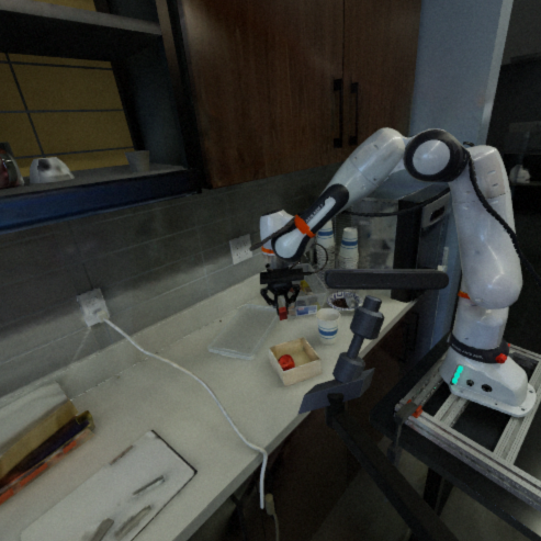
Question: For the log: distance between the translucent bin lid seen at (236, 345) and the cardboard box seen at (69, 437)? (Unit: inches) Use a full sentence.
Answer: The translucent bin lid seen at (236, 345) and the cardboard box seen at (69, 437) are 21.9 in apart.

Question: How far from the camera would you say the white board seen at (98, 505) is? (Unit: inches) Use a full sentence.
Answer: Judging by eye, the white board seen at (98, 505) is 26.8 in from the camera.

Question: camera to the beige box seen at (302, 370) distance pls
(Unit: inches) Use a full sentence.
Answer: The beige box seen at (302, 370) is at a depth of 37.5 in.

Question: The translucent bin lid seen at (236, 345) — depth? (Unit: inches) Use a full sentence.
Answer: Relative to the camera, the translucent bin lid seen at (236, 345) sits at a depth of 45.7 in.

